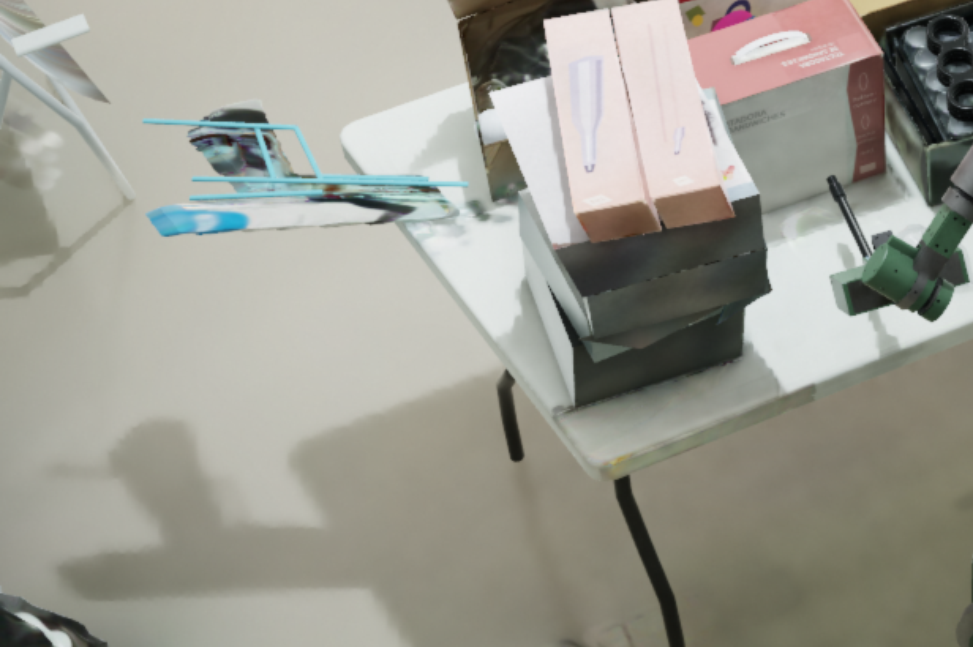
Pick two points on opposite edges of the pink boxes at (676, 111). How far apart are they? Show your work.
Physical size ≈ 8.1 cm
Edge pixels: (635, 122), (701, 105)
Apparent size = √((701 - 635)² + (122 - 105)²) = 68 px
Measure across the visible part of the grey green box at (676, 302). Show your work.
Physical size ≈ 22.1 cm
Edge pixels: (591, 329), (765, 276)
Apparent size = √((765 - 591)² + (329 - 276)²) = 182 px
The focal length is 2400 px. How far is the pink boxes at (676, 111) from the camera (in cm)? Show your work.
Distance from the camera = focal length × physical size / apparent size = 2400 × 8.1 / 68 = 285.9 cm
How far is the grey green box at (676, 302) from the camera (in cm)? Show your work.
Distance from the camera = focal length × physical size / apparent size = 2400 × 22.1 / 182 = 291.4 cm
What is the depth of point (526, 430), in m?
3.951
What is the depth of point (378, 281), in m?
4.207
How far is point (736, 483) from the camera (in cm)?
383.5
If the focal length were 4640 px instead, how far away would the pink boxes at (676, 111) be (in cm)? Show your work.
Distance from the camera = focal length × physical size / apparent size = 4640 × 8.1 / 68 = 552.7 cm
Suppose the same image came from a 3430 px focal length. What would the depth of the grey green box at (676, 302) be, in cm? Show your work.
Distance from the camera = focal length × physical size / apparent size = 3430 × 22.1 / 182 = 416.5 cm
